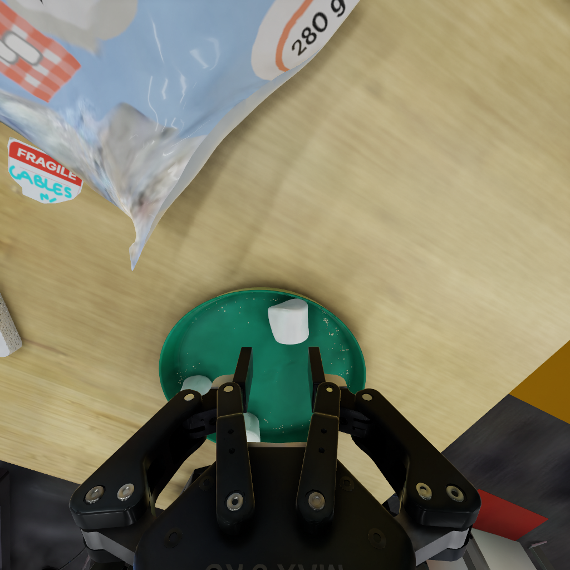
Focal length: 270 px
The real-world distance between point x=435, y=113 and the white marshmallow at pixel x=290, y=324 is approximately 0.175 metres.
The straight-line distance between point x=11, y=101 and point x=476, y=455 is 1.992 metres.
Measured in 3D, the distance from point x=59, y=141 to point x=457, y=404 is 0.392 metres.
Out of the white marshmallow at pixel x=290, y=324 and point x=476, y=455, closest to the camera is the white marshmallow at pixel x=290, y=324.
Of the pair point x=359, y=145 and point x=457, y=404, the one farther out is point x=457, y=404.
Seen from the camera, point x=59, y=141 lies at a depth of 0.152 metres.
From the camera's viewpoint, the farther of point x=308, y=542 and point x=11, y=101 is point x=11, y=101.
